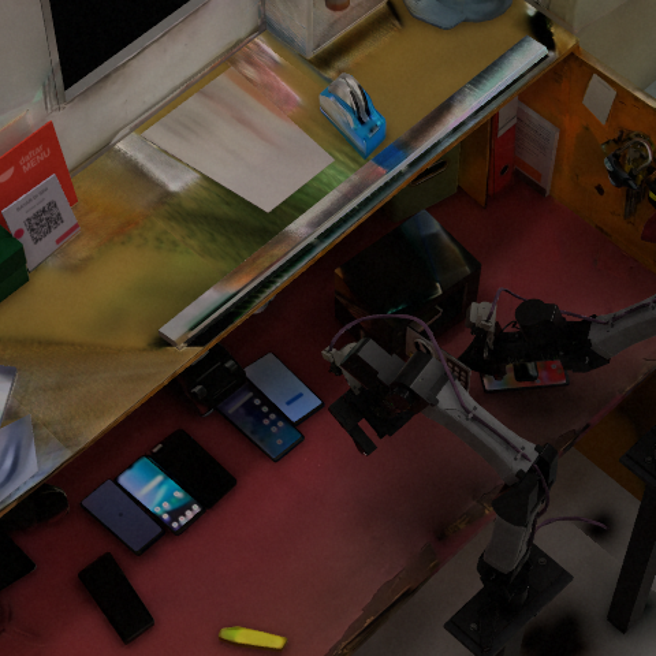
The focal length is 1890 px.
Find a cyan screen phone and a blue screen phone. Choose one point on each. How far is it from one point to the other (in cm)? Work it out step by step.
Cyan screen phone: at (166, 495), depth ≈ 339.4 cm
Blue screen phone: at (272, 442), depth ≈ 344.5 cm
Difference across the image ≈ 21.4 cm
Depth difference = 344.5 - 339.4 = 5.1 cm
Distance = sqrt(difference across the image^2 + depth difference^2) = sqrt(21.4^2 + 5.1^2) = 22.0 cm
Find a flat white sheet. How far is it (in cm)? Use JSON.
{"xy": [250, 129], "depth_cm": 329.7}
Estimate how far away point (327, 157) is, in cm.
325.7
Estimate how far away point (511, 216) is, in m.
3.707
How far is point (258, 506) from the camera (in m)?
3.384
